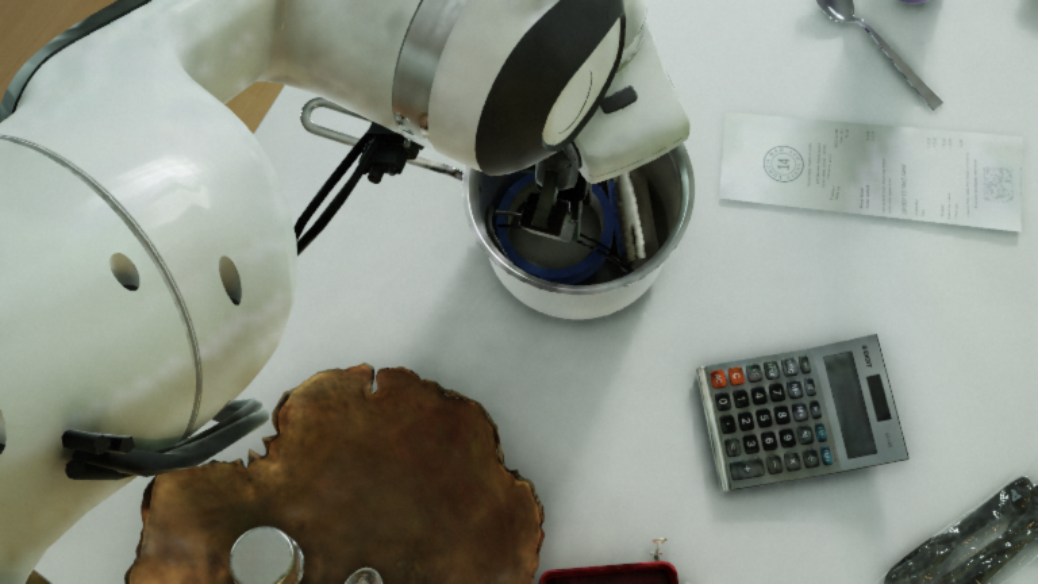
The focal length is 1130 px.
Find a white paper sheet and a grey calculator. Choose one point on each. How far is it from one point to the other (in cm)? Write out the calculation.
White paper sheet: pixel (850, 172), depth ≈ 94.8 cm
Grey calculator: pixel (757, 399), depth ≈ 87.9 cm
Difference across the image ≈ 20.5 cm
Depth difference = 94.8 - 87.9 = 6.9 cm
Total distance = √(difference across the image² + depth difference²) = √(20.5² + 6.9²) = 21.6 cm
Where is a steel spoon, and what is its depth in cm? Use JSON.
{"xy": [844, 8], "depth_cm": 99.5}
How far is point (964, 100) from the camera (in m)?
0.966
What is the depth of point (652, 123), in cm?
60.8
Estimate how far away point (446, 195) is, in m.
0.961
